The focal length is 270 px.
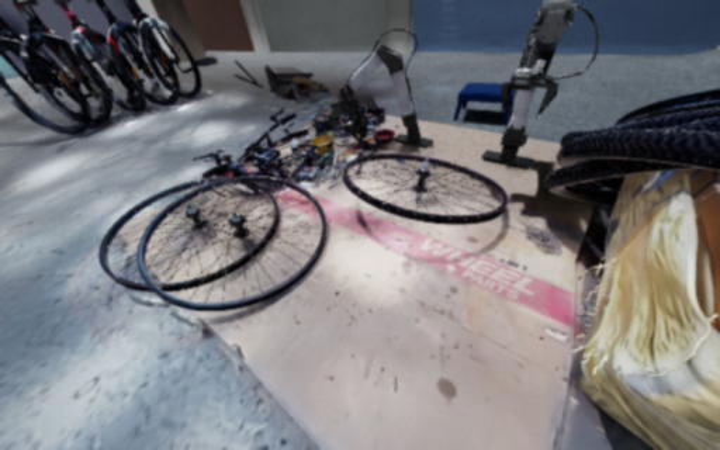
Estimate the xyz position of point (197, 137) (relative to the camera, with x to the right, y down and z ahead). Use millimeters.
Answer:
(-1114, -603, 1833)

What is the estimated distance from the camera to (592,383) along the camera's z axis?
1.625ft

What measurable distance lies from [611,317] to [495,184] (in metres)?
0.560

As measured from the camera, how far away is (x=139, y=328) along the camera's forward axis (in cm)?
74.2

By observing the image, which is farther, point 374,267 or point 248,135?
point 248,135

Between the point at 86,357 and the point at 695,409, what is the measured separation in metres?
1.182

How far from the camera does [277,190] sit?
1.180 meters

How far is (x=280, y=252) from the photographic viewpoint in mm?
853

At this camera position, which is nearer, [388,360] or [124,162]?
[388,360]

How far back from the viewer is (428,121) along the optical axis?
163.3 centimetres

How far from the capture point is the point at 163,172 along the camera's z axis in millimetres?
1469

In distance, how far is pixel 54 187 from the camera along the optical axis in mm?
1467

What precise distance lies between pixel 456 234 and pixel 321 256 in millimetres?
445

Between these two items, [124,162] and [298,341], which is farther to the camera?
[124,162]

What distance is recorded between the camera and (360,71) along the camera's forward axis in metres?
1.194

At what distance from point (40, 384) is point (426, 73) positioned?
2.906 m

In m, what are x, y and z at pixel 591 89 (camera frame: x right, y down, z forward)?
(1.537, -0.902, 1.776)
